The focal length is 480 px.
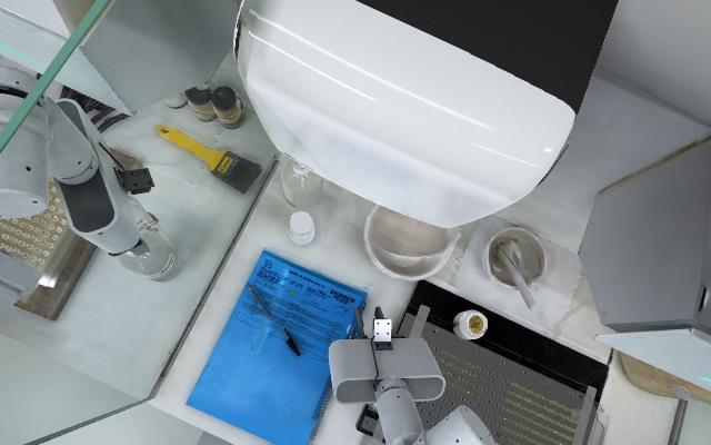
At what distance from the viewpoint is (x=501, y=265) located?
96.8 centimetres

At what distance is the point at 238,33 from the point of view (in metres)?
0.404

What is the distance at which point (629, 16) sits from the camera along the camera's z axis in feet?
1.400

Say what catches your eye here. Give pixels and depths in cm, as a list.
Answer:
- blue folder (264, 383): 87.2 cm
- perforated capsule tray (490, 387): 86.5 cm
- white pestle (508, 259): 93.2 cm
- open white bottle (460, 329): 87.6 cm

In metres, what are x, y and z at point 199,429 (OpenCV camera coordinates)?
(-0.549, 0.729, 1.672)

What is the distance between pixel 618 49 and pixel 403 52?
0.767 feet

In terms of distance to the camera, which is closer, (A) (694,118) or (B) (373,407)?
(A) (694,118)

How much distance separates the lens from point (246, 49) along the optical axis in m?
0.406

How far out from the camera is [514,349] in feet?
3.026

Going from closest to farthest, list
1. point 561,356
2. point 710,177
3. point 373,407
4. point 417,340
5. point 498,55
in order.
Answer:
1. point 498,55
2. point 710,177
3. point 417,340
4. point 373,407
5. point 561,356

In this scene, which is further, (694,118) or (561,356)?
(561,356)

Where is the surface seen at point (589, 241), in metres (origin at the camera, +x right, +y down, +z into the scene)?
(0.330, 0.027, 0.670)

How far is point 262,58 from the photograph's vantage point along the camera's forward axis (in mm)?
405

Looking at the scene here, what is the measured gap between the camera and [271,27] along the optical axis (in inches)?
15.42

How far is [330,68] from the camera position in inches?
15.42

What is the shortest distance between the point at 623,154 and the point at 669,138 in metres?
0.064

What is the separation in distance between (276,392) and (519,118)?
0.684m

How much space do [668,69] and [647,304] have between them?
0.765 feet
